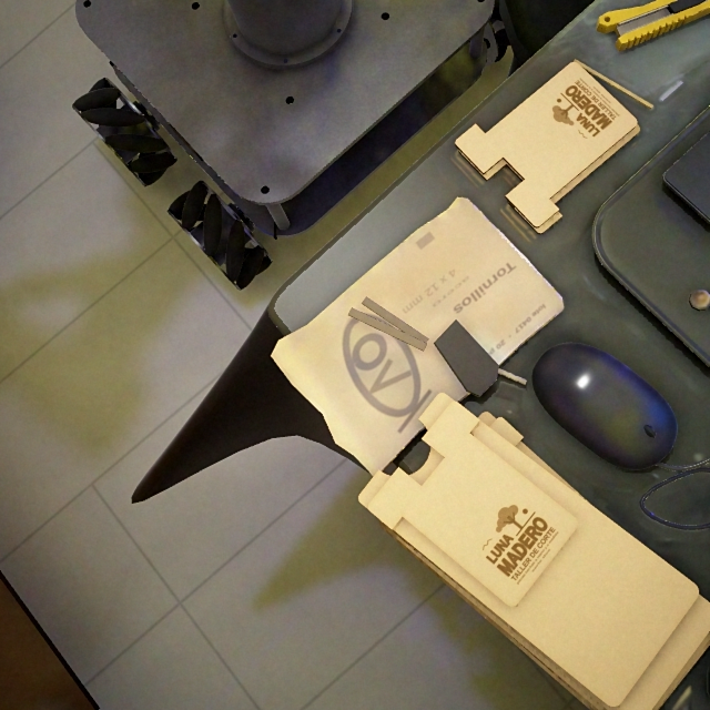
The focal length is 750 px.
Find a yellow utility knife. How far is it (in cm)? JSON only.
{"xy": [631, 20], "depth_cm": 54.7}
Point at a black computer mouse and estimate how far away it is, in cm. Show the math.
Location: (622, 429)
Edge pixels: (542, 355), (667, 454)
Size in the image = sqrt((667 - 542)**2 + (454 - 355)**2) = 159 px
Physical size ~ 10.1 cm
Distance from the camera = focal length * physical size / size in the image = 750 * 10.1 / 159 = 47.6 cm
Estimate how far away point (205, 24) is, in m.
1.12
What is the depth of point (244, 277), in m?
1.25
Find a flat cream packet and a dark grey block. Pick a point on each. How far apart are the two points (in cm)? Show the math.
Flat cream packet: pixel (496, 284), depth ~ 52.3 cm
Dark grey block: pixel (467, 358), depth ~ 50.7 cm
Offset across the image ~ 5.6 cm
Depth offset = 52.3 - 50.7 = 1.6 cm
Distance = sqrt(offset across the image**2 + depth offset**2) = sqrt(5.6**2 + 1.6**2) = 5.8 cm
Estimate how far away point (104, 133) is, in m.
1.28
